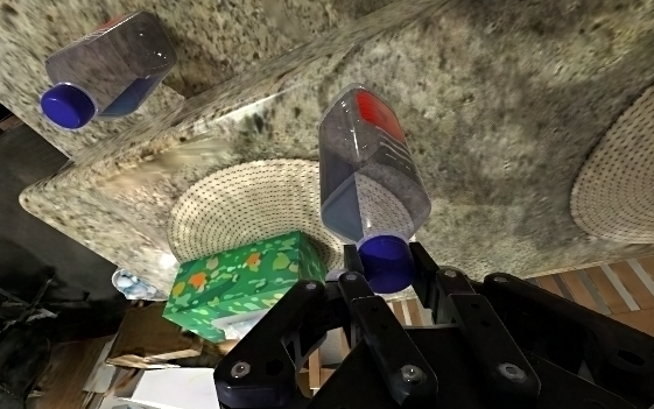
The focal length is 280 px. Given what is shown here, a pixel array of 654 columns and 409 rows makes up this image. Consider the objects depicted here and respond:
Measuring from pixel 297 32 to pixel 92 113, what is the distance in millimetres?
237

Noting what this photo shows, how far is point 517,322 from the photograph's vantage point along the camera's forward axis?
121mm

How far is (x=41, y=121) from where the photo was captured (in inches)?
16.24

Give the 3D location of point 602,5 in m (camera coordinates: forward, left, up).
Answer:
(0.250, -0.216, 0.154)

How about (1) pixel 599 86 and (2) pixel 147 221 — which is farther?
(2) pixel 147 221

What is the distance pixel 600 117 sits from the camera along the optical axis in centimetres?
31.7

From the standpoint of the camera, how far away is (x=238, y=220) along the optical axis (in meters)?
0.397

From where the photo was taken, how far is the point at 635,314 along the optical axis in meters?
0.550

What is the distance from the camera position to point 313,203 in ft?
1.245

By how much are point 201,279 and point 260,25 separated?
0.352m

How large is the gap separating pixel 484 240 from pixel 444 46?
310 millimetres

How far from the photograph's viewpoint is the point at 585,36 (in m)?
0.265

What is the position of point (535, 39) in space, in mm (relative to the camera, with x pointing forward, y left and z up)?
(264, -176, 138)

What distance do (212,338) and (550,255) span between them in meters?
0.595

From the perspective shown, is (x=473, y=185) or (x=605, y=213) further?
(x=605, y=213)

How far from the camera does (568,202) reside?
402 mm

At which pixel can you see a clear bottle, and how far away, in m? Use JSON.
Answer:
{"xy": [128, 77], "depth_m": 0.265}

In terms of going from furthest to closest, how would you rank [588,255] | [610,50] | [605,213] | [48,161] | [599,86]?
[48,161]
[588,255]
[605,213]
[599,86]
[610,50]
